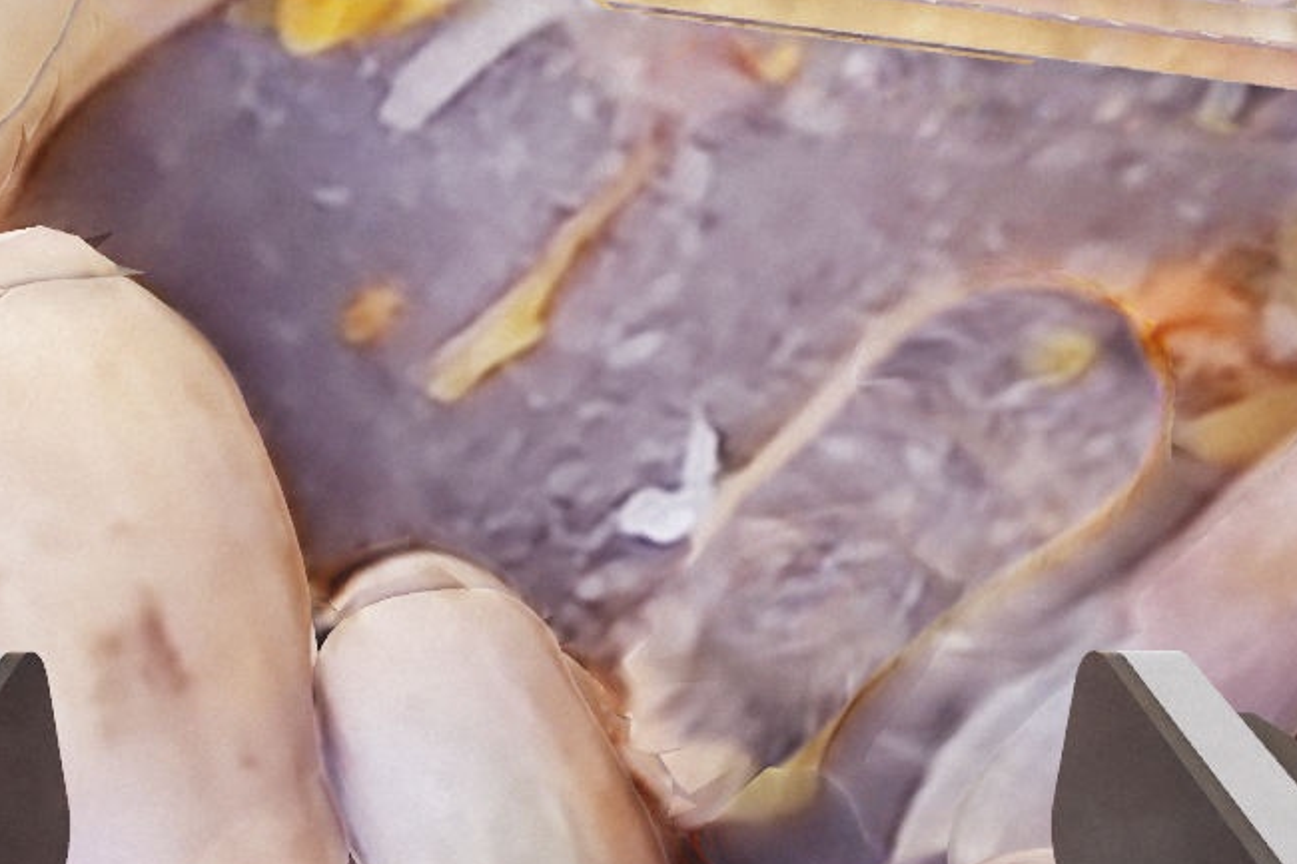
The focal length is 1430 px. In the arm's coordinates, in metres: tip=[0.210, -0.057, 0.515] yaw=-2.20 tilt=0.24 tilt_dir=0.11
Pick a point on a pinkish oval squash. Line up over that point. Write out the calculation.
Pinkish oval squash: at (158, 519)
Going straight down, the gripper lands at: (734, 288)
Error right in the picture ≈ -0.203 m
Error up in the picture ≈ -0.078 m
Picture right, in the arm's axes = (cos(yaw), sin(yaw)) = (cos(-2.20), sin(-2.20)) = (-0.589, -0.808)
Picture up, in the arm's axes = (-sin(yaw), cos(yaw)) = (0.808, -0.589)
Move = error right * picture right + error up * picture up = -0.203 * (-0.589, -0.808) + (-0.078) * (0.808, -0.589) = (0.057, 0.210) m
Goal = tip + move = (0.210, -0.057) + (0.057, 0.210) = (0.267, 0.153) m
Length of the move = sqrt(0.057^2 + 0.210^2) = 0.218 m
Lined up to begin with (within 0.02 m)? 0.218 >= 0.02, so no
